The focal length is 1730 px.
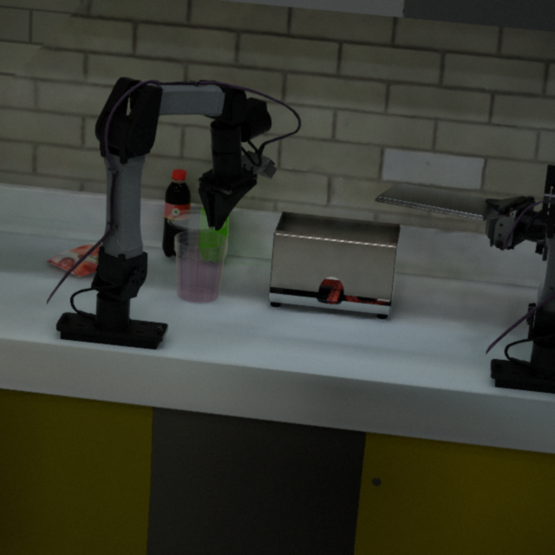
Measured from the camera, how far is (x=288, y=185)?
11.902 feet

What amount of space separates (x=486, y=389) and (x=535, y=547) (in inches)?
12.91

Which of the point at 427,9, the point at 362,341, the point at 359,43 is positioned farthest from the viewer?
the point at 359,43

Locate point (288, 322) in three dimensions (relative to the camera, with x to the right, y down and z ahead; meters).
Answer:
(0.021, 0.086, 3.337)

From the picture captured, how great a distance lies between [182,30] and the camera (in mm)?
3539

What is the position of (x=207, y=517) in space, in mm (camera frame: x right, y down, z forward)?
(-132, 452, 3253)

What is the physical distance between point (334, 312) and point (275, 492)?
1.300 feet

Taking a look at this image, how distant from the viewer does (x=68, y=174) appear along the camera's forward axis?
3676 mm

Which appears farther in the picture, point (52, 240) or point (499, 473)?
point (52, 240)

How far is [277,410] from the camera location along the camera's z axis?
3149mm

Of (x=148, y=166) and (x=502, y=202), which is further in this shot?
(x=148, y=166)

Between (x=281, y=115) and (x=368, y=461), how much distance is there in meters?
0.803

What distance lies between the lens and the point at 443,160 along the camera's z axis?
11.716 feet

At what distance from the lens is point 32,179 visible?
3.689 m

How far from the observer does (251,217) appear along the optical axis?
3.641 m

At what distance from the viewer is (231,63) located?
11.651ft

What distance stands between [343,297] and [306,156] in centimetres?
35.8

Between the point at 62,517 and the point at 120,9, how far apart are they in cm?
104.1

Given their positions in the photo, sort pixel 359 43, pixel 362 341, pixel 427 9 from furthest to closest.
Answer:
pixel 359 43
pixel 362 341
pixel 427 9

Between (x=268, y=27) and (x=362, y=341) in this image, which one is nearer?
(x=362, y=341)

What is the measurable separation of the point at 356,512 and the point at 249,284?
559 millimetres

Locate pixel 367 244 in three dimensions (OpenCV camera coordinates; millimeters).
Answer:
(174, -65, 3340)

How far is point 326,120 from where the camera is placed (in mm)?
3570
